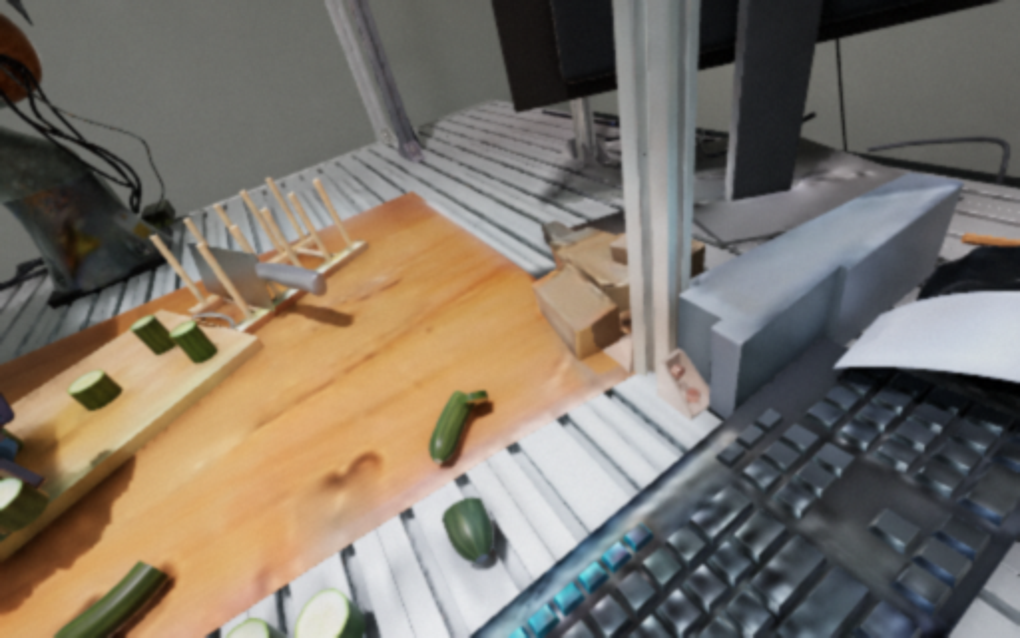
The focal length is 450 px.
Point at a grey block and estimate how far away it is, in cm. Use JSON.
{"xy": [841, 294], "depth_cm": 31.4}
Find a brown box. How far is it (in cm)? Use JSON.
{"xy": [578, 321], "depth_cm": 38.2}
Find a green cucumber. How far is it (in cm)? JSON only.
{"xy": [146, 585], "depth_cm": 29.8}
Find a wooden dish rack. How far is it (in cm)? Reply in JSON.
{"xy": [327, 268], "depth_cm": 62.3}
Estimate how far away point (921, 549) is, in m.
0.221
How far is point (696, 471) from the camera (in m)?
0.279
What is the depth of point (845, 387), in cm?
30.0
